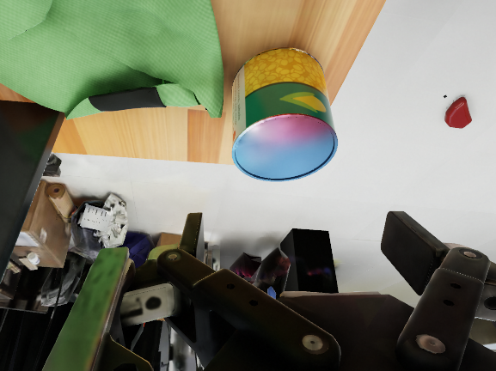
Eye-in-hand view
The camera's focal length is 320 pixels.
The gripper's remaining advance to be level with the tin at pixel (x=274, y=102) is 3.4 cm.
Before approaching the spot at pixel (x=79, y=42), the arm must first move 12.2 cm to the left and 8.4 cm up.
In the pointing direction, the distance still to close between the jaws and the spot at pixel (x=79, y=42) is 6.3 cm.
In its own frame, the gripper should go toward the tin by 0.7 cm to the left and 5.3 cm up.
